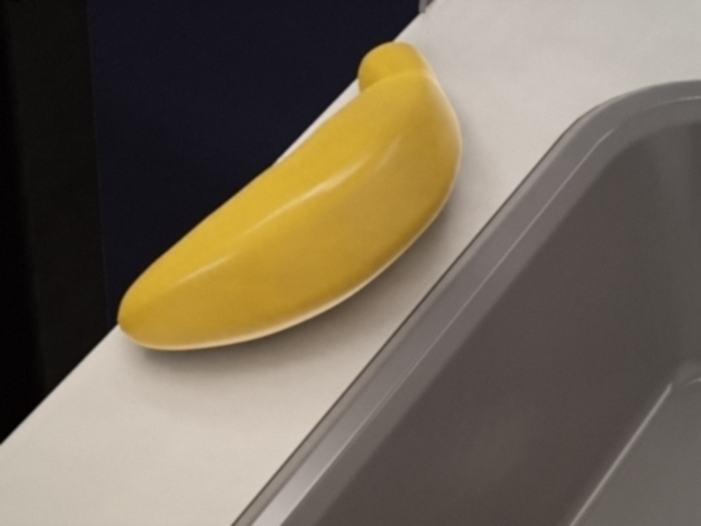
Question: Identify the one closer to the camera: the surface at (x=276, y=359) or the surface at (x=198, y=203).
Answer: The surface at (x=276, y=359)

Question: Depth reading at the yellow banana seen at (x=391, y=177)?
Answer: About 50.1 cm

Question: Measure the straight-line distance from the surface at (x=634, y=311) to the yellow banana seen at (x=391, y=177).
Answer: About 9.0 cm

